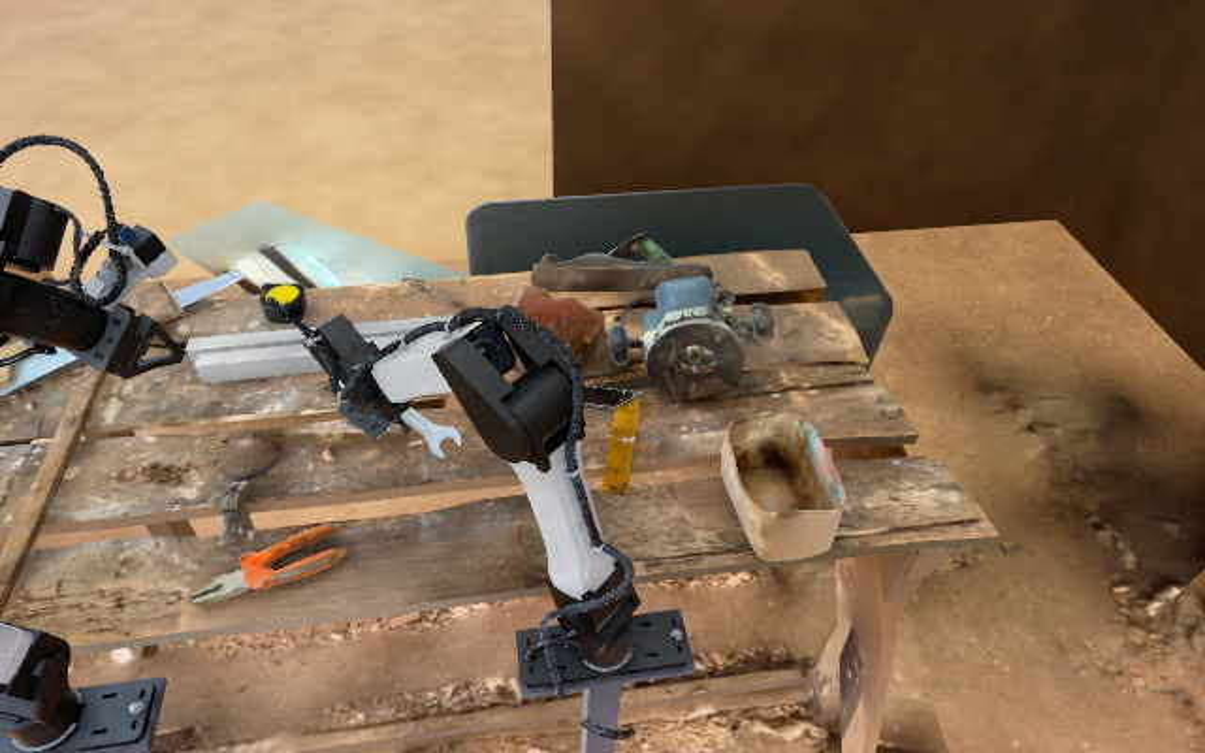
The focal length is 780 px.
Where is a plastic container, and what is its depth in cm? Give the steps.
Location: (803, 497)
Edge pixels: (754, 416), (813, 555)
Apparent span = √((813 − 754)² + (555 − 416)²) = 151 px
Physical span ≈ 20.6 cm
Distance from the camera = focal length × physical span ÷ apparent span = 780 × 20.6 ÷ 151 = 106.4 cm
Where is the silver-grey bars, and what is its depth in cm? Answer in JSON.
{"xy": [236, 343], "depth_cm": 127.2}
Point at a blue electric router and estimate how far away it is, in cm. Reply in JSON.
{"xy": [688, 324], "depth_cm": 118.3}
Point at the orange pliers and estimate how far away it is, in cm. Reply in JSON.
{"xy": [264, 575], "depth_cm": 100.5}
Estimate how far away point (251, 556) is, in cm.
102.7
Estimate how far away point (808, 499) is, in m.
1.13
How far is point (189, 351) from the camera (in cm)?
126.2
